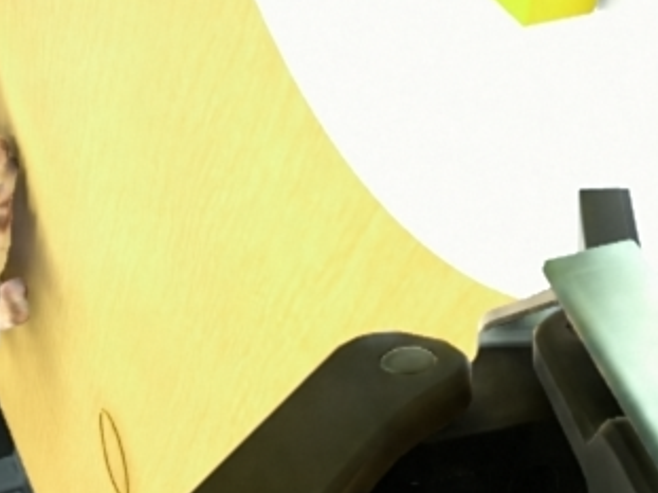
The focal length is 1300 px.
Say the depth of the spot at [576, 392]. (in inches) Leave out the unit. 4.5
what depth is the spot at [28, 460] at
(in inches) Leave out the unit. 36.6
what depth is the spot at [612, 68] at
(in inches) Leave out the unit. 8.6
